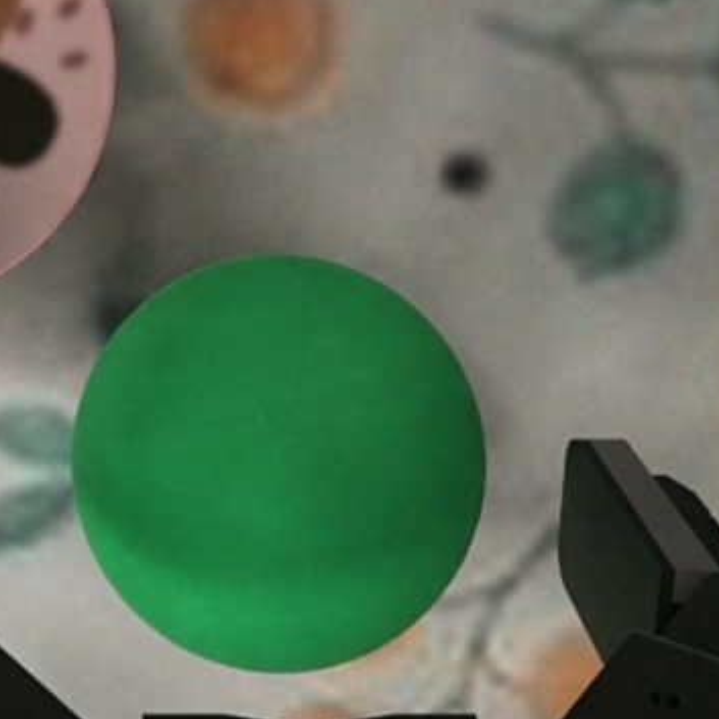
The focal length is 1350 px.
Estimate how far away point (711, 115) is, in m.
0.21
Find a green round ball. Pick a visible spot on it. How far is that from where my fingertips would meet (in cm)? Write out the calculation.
Where the fingertips would meet: at (267, 486), depth: about 19.0 cm
Green round ball: at (290, 546), depth: about 16.9 cm
Ahead = object depth - fingertip depth = 16.9 - 19.0 = -2.1 cm
Right of the fingertips: about 0.2 cm
Down from the fingertips: about 0.4 cm
Distance = sqrt(ahead^2 + right^2 + down^2) = sqrt((-2.1)^2 + 0.2^2 + 0.4^2) = 2.1 cm
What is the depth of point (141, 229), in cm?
21.9
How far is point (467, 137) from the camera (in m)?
0.21
